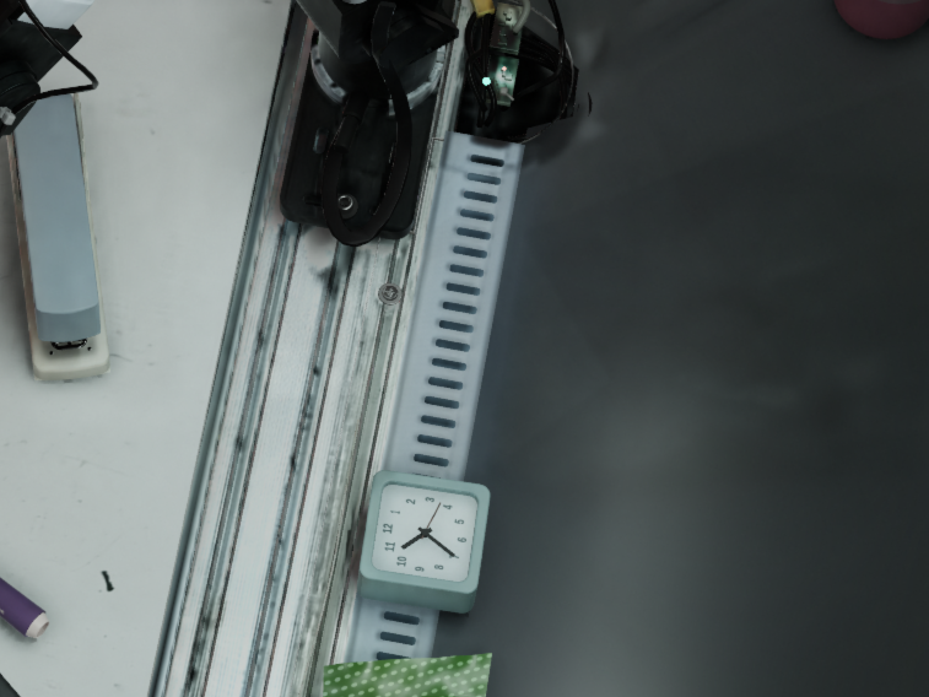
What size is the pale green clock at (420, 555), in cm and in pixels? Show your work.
Real span ≈ 6.5 cm
Edges: (413, 606), (433, 477)
Apparent span = sqrt((433 - 413)^2 + (606 - 477)^2) = 131 px
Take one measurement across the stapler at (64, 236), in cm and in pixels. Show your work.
Real span ≈ 4.0 cm
Edges: (18, 242), (94, 233)
Apparent span = sqrt((94 - 18)^2 + (242 - 233)^2) = 77 px
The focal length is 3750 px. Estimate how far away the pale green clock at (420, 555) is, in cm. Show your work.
Distance from the camera = focal length * real span / apparent span = 3750 * 6.5 / 131 = 186.1 cm
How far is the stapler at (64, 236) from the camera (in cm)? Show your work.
Distance from the camera = focal length * real span / apparent span = 3750 * 4.0 / 77 = 194.8 cm
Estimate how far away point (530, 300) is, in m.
1.97
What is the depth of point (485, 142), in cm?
199.9
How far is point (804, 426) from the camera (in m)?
1.95
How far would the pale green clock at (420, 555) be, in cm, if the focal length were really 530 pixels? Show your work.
Distance from the camera = focal length * real span / apparent span = 530 * 6.5 / 131 = 26.3 cm
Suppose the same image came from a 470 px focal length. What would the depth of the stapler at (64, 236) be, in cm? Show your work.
Distance from the camera = focal length * real span / apparent span = 470 * 4.0 / 77 = 24.4 cm
